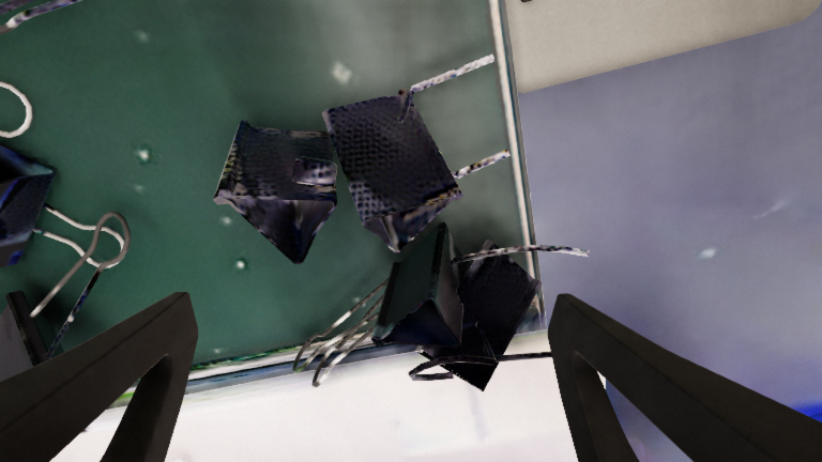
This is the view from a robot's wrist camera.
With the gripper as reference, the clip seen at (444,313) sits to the right.
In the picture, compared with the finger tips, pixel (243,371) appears lower.
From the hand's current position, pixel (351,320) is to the left.
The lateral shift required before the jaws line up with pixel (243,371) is 7.2 cm to the left.
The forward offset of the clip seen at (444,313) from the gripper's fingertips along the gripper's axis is 3.3 cm.
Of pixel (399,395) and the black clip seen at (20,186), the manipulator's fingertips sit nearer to pixel (399,395).
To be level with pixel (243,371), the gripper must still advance 7.9 cm.
